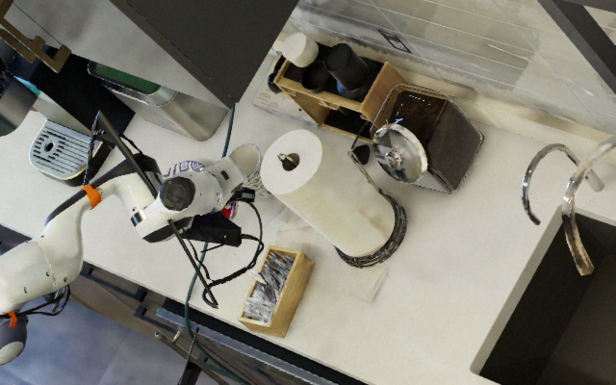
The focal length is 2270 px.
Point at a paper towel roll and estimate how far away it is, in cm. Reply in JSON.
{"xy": [339, 216], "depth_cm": 449.7}
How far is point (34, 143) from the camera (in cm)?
527.5
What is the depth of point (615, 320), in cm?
455.6
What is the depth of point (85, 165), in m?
5.151
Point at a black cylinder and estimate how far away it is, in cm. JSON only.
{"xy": [346, 72], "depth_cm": 456.7}
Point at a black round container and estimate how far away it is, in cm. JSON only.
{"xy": [320, 80], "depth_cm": 468.5}
